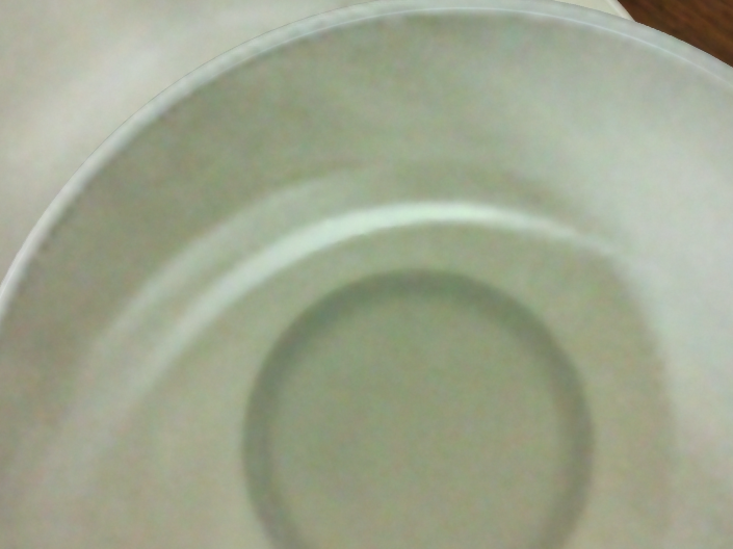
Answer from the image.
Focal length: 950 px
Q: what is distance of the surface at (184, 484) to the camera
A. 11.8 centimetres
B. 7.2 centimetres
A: A.
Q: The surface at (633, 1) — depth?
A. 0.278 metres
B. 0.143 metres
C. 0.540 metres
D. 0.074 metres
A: A.
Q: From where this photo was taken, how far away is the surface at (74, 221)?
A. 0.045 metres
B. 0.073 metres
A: B.
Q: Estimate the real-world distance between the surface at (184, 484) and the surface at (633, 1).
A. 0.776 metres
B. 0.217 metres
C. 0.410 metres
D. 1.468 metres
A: B.
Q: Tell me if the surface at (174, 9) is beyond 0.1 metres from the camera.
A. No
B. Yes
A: B.
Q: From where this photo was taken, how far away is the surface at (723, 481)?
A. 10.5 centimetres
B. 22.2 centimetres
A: A.
